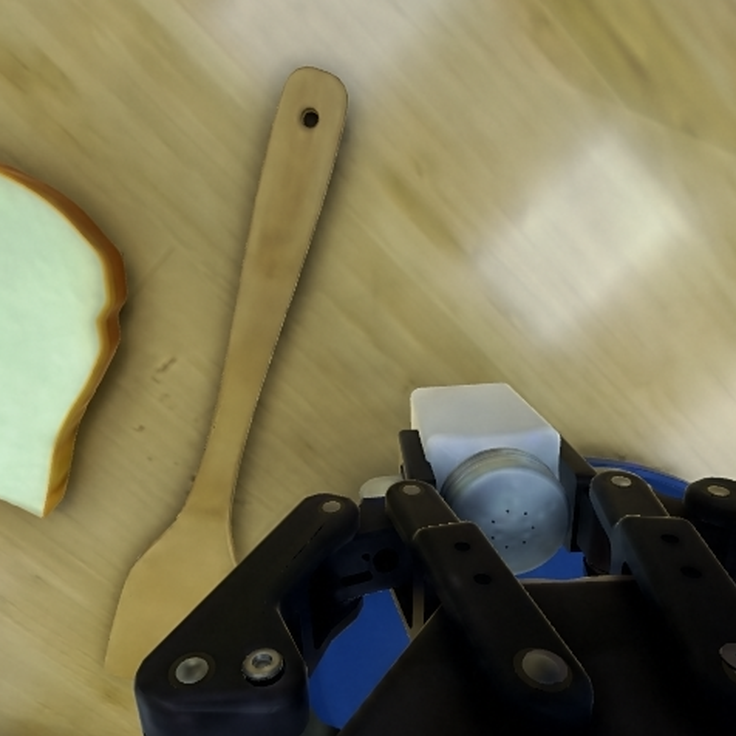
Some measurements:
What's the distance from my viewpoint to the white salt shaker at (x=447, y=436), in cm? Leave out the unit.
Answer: 14
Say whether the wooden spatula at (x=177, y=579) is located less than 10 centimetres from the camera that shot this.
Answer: No
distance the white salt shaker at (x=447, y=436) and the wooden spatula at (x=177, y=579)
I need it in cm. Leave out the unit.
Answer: 18
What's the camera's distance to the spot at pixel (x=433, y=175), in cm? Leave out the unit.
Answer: 21
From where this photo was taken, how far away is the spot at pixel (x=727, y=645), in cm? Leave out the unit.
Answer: 7
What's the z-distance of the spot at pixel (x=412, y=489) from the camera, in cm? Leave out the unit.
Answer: 12
